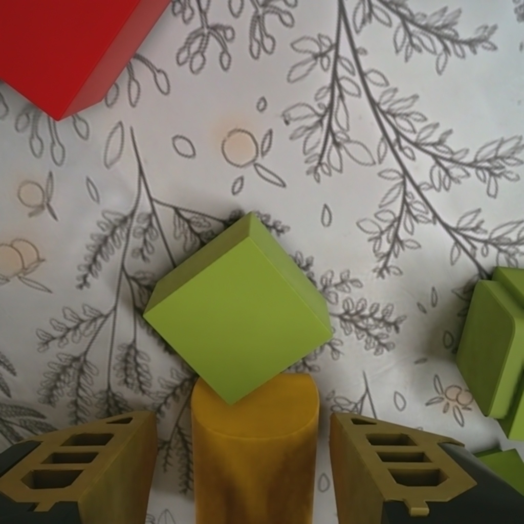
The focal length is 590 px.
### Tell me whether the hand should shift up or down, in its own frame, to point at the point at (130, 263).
up

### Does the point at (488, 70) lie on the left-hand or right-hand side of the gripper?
right

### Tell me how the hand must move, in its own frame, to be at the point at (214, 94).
left 6 millimetres, up 89 millimetres and forward 10 millimetres

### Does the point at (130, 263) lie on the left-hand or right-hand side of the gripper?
left

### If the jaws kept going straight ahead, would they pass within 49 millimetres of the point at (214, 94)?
no

